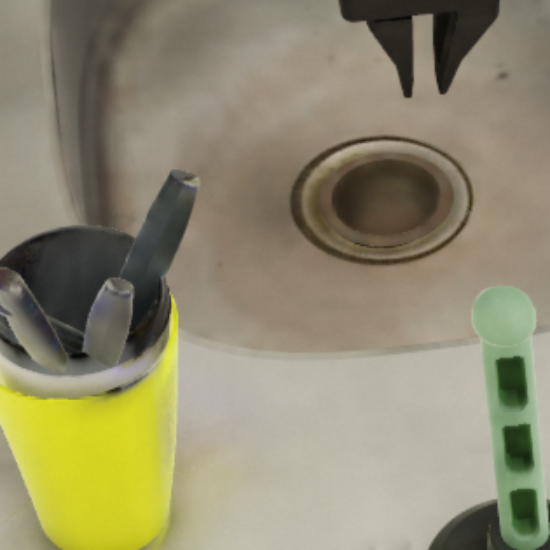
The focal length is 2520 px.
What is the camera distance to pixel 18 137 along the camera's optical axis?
1182 mm

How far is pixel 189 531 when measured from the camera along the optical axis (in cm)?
101.8

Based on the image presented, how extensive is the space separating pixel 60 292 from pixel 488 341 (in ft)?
0.647

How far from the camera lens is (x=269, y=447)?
104.5 cm

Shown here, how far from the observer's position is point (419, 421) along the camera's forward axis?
1051 mm

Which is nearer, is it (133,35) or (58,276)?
(58,276)

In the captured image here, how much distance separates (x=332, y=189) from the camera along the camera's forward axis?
4.272 feet

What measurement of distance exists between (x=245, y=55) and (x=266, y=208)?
0.113 meters

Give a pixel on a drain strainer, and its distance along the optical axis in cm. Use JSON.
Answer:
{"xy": [362, 185], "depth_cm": 131.8}

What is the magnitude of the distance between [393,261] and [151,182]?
0.440 ft

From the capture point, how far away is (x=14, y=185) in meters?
1.160

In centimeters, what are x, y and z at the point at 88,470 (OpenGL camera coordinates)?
(-7.0, -7.4, -95.6)

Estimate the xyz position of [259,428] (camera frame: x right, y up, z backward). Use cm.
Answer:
(-0.7, -6.4, -105.3)

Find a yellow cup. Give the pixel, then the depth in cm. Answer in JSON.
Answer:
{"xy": [72, 467], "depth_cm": 95.4}

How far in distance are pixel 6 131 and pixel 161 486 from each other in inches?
10.21

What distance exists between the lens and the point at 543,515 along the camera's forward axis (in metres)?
0.917

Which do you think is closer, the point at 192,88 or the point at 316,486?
the point at 316,486

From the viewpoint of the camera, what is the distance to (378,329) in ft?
4.033

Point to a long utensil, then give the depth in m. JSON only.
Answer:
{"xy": [13, 299], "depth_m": 0.842}

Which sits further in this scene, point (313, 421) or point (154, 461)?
point (313, 421)
